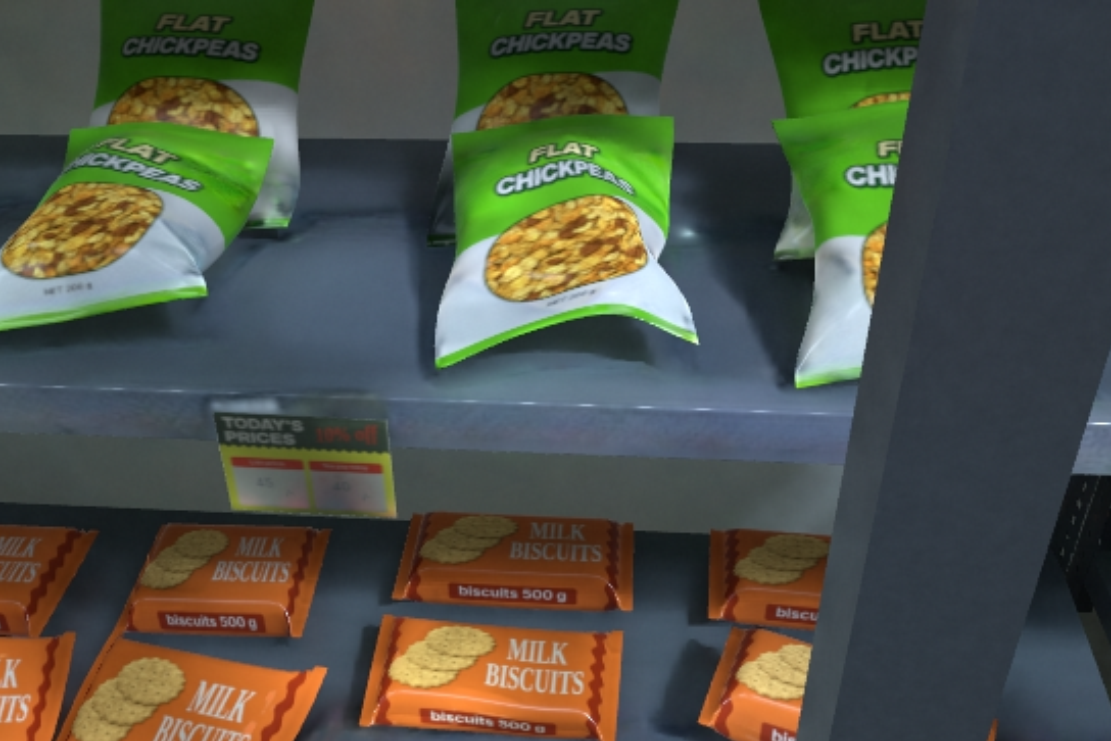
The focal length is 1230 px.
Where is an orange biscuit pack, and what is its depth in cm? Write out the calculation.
Pixel: (248, 568)
Endpoints: (139, 577), (316, 583)
Apparent size = √((316 − 139)² + (583 − 577)²) = 177 px
True size ≈ 15.5 cm
Depth = focal length × true size / apparent size = 1230 × 15.5 / 177 = 107.7 cm
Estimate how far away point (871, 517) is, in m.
0.301
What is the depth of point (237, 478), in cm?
72.1
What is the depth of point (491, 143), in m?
0.807
